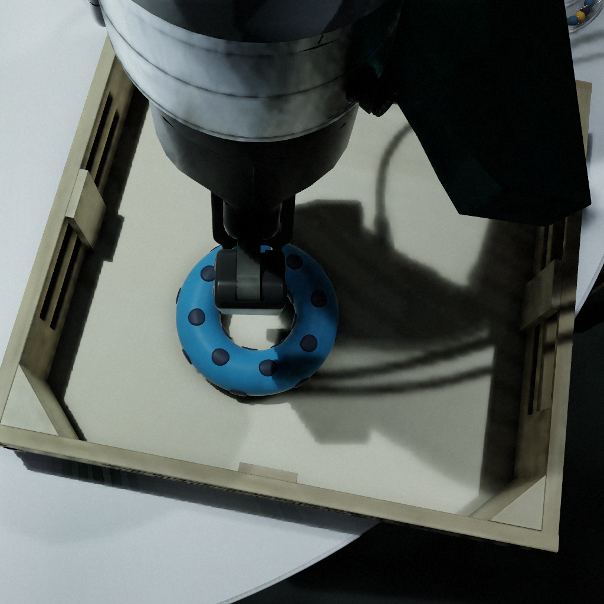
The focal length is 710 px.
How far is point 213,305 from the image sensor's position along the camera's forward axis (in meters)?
0.415

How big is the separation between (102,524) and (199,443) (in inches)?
2.73

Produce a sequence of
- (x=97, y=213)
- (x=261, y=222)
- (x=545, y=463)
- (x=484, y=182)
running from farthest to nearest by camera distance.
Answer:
(x=97, y=213), (x=545, y=463), (x=261, y=222), (x=484, y=182)

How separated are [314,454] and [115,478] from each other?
0.378 feet

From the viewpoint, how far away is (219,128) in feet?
0.654

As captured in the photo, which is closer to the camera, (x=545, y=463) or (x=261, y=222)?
(x=261, y=222)

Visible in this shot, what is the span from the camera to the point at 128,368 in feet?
1.395

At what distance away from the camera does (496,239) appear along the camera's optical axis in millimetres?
463

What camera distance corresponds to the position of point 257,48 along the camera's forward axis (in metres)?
0.164

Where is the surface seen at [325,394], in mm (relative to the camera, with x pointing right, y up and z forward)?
(14, -55, 427)

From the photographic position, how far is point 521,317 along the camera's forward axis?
446mm

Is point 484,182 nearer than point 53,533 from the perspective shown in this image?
Yes

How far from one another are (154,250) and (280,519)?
181 mm

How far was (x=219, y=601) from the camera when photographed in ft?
1.289

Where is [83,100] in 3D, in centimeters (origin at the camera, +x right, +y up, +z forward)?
(-14.7, 13.6, 48.0)

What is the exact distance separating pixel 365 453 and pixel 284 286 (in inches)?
6.99

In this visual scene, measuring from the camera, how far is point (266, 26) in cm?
15.6

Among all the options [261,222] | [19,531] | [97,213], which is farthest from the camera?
[97,213]

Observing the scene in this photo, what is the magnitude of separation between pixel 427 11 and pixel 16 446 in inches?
11.44

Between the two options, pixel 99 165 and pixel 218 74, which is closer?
pixel 218 74

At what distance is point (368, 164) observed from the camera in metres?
0.474

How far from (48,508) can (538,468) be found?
27.3 centimetres

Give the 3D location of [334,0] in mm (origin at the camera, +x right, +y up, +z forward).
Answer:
(7, 66, 155)
